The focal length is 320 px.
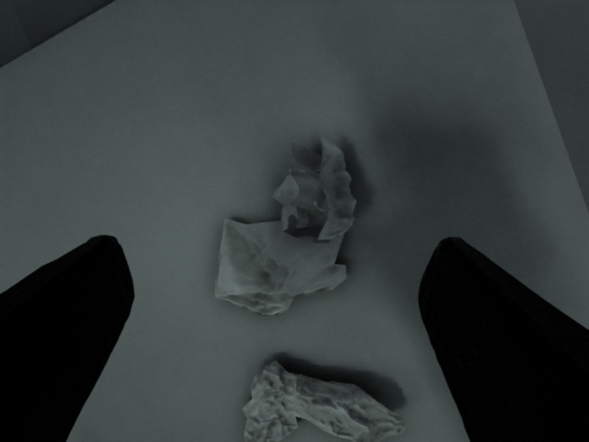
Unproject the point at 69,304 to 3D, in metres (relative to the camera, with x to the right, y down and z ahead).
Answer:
(-0.045, 0.017, 0.063)

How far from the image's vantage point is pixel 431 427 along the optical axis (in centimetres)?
20.4

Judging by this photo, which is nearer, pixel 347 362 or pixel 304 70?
pixel 304 70

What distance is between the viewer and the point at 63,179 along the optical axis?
185 mm

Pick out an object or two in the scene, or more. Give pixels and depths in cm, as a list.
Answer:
- white crumpled tissue [304, 212]: 13.9 cm

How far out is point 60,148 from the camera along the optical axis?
0.182 m

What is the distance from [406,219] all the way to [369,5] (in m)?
0.116

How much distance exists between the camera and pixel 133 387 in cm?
20.5

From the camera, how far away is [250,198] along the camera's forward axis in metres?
0.184

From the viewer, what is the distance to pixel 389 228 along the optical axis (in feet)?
0.604

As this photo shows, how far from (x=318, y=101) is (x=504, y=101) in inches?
3.95

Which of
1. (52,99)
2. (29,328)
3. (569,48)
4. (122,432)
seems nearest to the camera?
(29,328)

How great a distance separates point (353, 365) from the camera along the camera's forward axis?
199 mm

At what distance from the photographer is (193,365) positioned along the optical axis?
0.662ft

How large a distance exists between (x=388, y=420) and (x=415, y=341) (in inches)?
1.88

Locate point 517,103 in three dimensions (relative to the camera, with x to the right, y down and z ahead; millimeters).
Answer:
(121, -63, 171)

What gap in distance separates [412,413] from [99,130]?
0.258 meters
